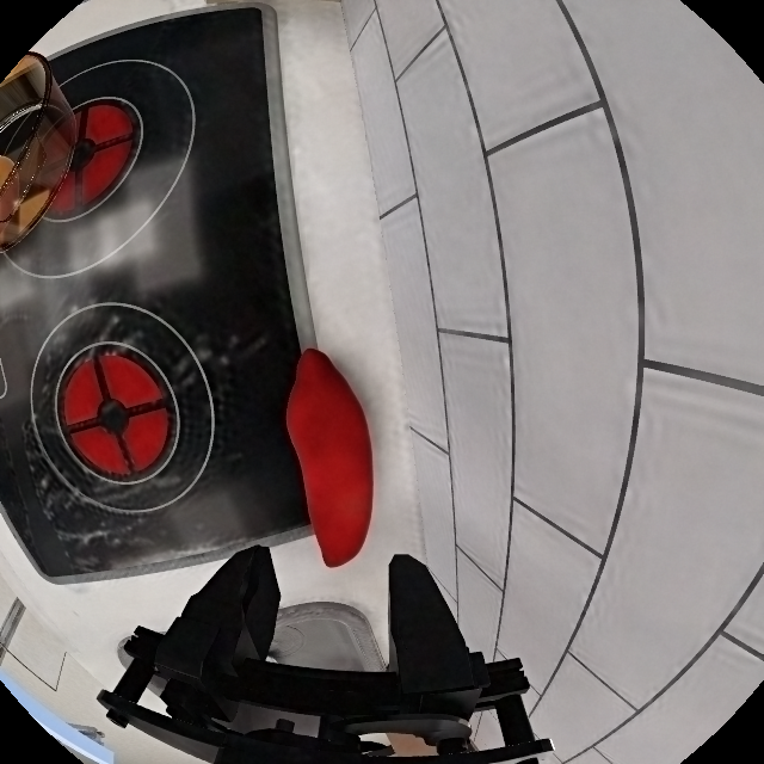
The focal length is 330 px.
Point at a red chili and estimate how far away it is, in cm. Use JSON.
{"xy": [332, 405], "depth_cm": 11.4}
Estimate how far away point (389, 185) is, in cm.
11.8
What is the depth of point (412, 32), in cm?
6.9
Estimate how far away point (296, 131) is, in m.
0.11
